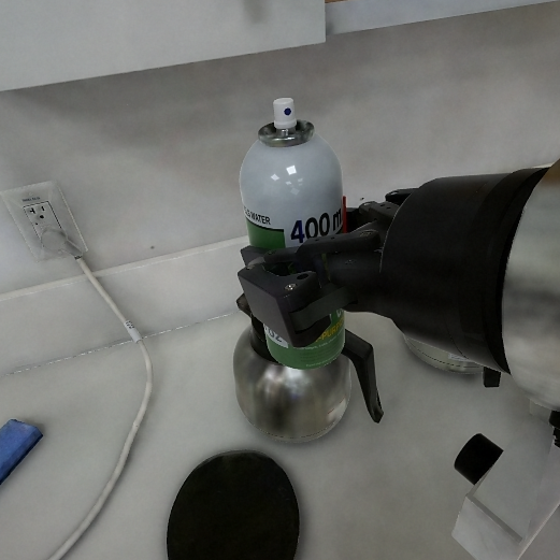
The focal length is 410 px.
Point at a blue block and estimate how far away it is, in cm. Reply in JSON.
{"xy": [4, 445], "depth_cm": 56.4}
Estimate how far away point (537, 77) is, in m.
0.707
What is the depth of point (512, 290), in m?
0.114
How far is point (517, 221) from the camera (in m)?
0.131
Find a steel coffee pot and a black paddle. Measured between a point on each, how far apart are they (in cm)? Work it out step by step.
Steel coffee pot: at (289, 397), depth ≈ 49.4 cm
Black paddle: at (244, 526), depth ≈ 46.1 cm
Difference across the image ≈ 14.4 cm
Depth difference = 49.4 − 46.1 = 3.3 cm
Total distance = √(difference across the image² + depth difference²) = √(14.4² + 3.3²) = 14.8 cm
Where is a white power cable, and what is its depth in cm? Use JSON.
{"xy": [109, 300], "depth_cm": 63.7}
